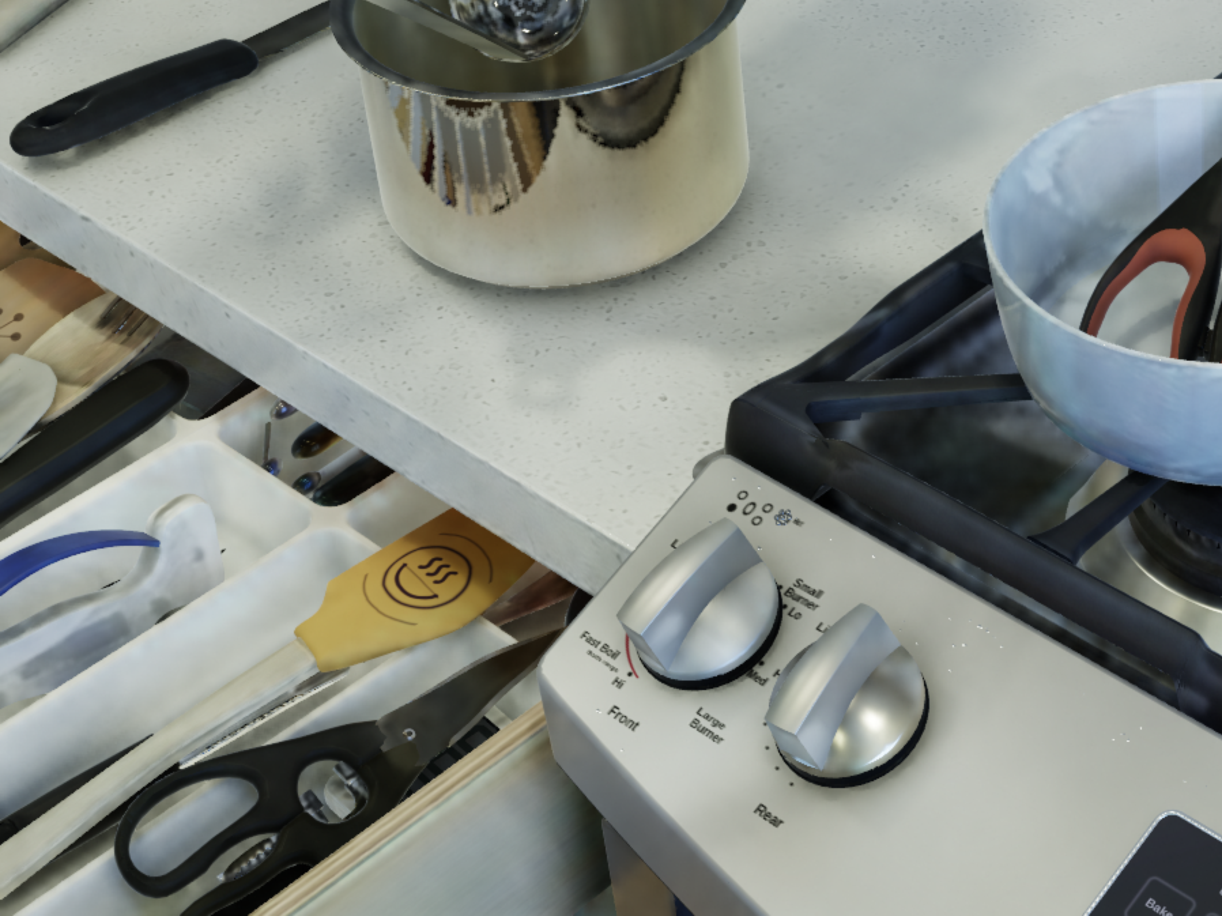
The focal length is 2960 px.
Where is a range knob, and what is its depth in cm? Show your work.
Pixel: (821, 705)
Edge pixels: (783, 760), (912, 657)
Apparent size = sqrt((912 - 783)^2 + (760 - 657)^2) = 165 px
True size: about 5.4 cm
Depth = focal length * true size / apparent size = 2960 * 5.4 / 165 = 96.9 cm
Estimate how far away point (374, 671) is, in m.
1.195
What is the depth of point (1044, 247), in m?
1.099
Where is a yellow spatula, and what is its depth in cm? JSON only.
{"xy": [444, 595], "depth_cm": 121.8}
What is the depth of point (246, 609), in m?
1.253
